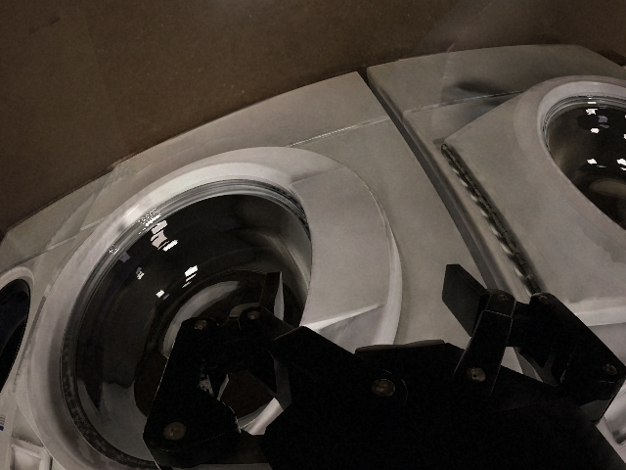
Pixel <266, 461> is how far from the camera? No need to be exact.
6 cm
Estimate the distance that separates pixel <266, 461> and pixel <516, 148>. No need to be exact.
38 cm
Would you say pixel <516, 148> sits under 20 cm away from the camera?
No
